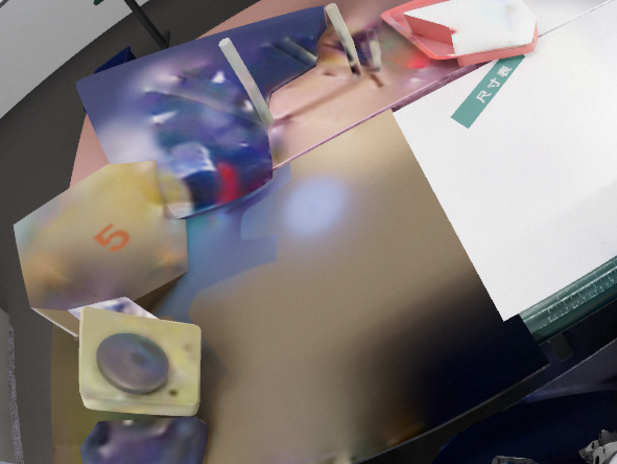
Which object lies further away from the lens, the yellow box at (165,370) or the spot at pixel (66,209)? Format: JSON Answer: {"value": "spot at pixel (66,209)"}
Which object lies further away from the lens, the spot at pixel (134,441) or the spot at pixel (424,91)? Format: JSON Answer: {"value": "spot at pixel (424,91)"}
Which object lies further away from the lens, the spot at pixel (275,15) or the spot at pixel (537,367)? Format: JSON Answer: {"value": "spot at pixel (275,15)"}
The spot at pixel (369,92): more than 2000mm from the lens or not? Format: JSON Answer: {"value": false}
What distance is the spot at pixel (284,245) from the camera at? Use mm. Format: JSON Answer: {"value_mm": 923}
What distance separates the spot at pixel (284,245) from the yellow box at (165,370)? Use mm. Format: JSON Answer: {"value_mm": 326}
